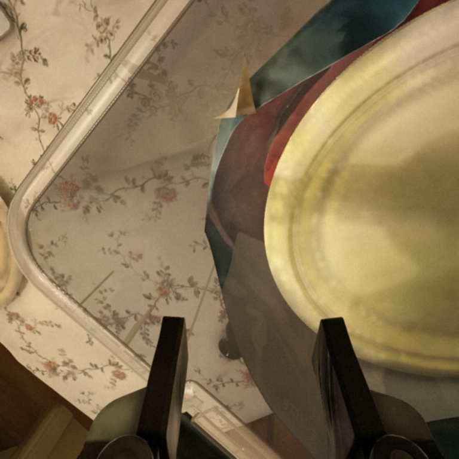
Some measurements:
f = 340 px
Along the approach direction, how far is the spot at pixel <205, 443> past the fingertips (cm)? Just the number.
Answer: 2.3
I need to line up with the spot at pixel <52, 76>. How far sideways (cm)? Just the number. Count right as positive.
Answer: -20.6
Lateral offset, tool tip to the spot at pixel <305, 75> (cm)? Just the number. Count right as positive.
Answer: 3.2
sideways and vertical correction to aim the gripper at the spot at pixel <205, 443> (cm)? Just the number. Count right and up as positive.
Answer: (-2.1, -12.2)
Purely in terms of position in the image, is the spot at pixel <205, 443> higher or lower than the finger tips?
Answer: lower
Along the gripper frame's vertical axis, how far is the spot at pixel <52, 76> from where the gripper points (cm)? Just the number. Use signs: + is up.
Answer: 3.7
